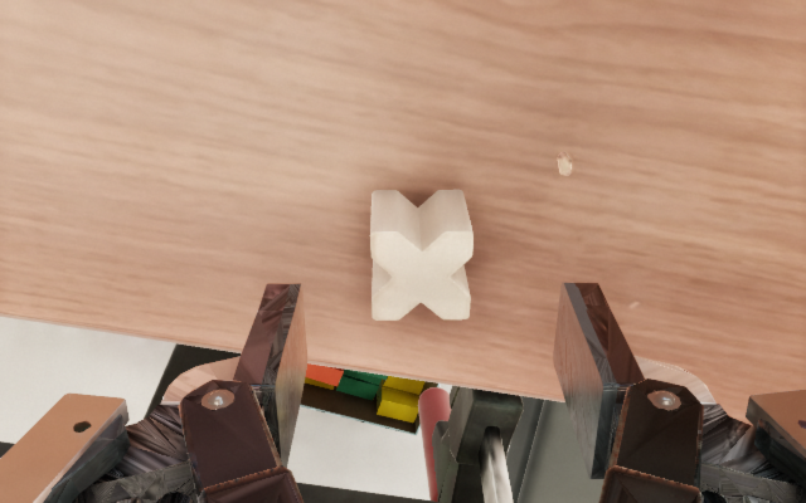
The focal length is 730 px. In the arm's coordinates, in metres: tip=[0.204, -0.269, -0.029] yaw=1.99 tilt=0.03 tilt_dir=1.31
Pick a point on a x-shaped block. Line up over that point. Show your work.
X-shaped block: at (416, 257)
Where the gripper would land: (427, 283)
Error right in the picture ≈ -0.002 m
Error up in the picture ≈ 0.008 m
Picture right, in the arm's axes = (cos(yaw), sin(yaw)) = (cos(1.99), sin(1.99)) = (-0.407, 0.913)
Picture up, in the arm's axes = (-sin(yaw), cos(yaw)) = (-0.913, -0.407)
Move = error right * picture right + error up * picture up = -0.002 * (-0.407, 0.913) + 0.008 * (-0.913, -0.407) = (-0.006, -0.005) m
New position = tip + move = (0.204, -0.269) + (-0.006, -0.005) = (0.198, -0.274) m
Distance to move = sqrt((-0.006)^2 + (-0.005)^2) = 0.008 m
Lined up before moving (within 0.02 m)? 0.008 < 0.02, so yes
